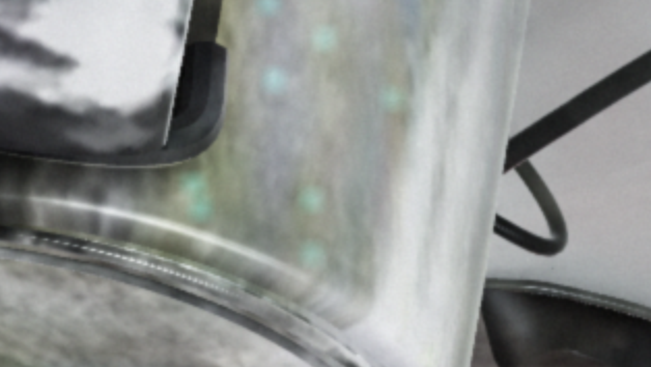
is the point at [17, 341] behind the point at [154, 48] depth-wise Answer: Yep.
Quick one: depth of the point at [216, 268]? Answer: 18.4cm.
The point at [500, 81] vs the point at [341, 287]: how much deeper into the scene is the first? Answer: 4.7cm.
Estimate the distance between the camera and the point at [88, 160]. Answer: 17.7cm.
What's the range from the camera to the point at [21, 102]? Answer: 16.4cm.
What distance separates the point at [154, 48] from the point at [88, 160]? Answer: 2.2cm.
